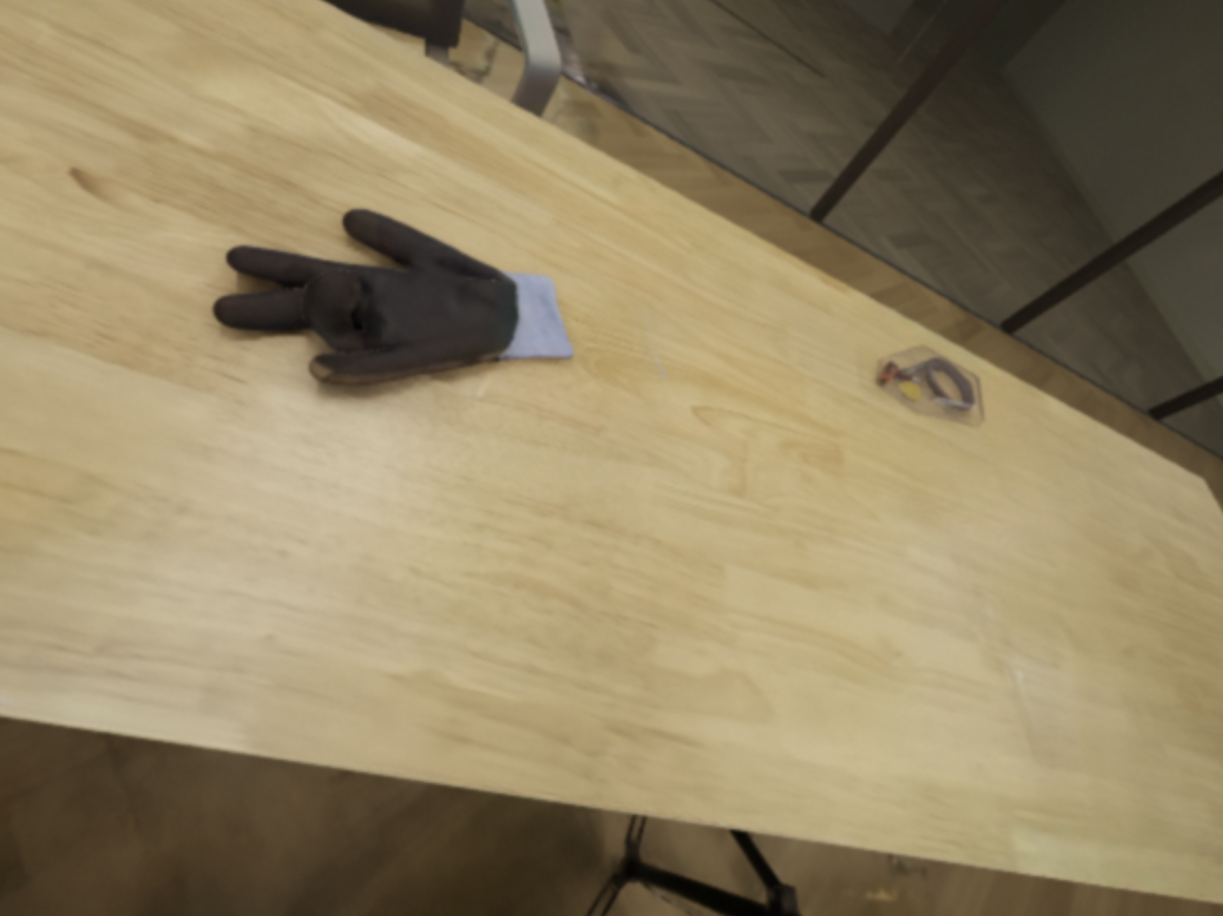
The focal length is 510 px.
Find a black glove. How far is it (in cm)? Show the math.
Position in the image: (403, 324)
Edges: (214, 316), (530, 275)
Apparent span = √((530 - 214)² + (316 - 275)²) = 319 px
Real span ≈ 18.1 cm
Distance from the camera = focal length · real span / apparent span = 510 · 18.1 / 319 = 28.9 cm
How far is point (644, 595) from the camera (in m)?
0.289
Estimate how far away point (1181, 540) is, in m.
0.627
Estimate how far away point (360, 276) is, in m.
0.291
